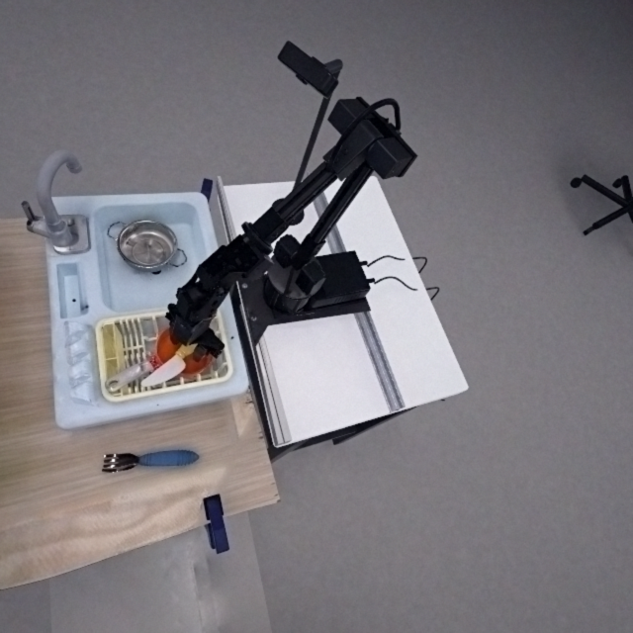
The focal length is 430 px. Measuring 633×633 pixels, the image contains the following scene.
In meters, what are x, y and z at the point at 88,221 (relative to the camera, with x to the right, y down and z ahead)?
(-0.380, -0.159, 0.709)

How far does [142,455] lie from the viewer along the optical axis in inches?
25.71

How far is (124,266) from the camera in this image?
75.8 cm

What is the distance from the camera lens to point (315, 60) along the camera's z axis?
0.55 meters

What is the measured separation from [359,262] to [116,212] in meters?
0.45

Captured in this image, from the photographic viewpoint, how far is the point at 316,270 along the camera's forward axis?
69.5cm

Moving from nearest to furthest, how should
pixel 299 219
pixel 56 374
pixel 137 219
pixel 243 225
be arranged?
pixel 243 225 < pixel 56 374 < pixel 137 219 < pixel 299 219

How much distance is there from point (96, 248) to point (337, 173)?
17.24 inches

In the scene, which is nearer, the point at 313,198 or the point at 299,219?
the point at 313,198

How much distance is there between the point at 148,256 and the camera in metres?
0.78

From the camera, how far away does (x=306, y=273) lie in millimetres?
688

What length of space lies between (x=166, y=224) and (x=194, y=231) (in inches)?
2.17

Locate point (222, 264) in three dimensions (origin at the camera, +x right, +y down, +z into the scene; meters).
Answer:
(-0.115, -0.063, 0.519)

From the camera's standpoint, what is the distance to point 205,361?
2.313 feet

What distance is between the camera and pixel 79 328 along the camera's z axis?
0.62m

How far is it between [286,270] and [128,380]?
0.995 feet

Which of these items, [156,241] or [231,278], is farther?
[156,241]
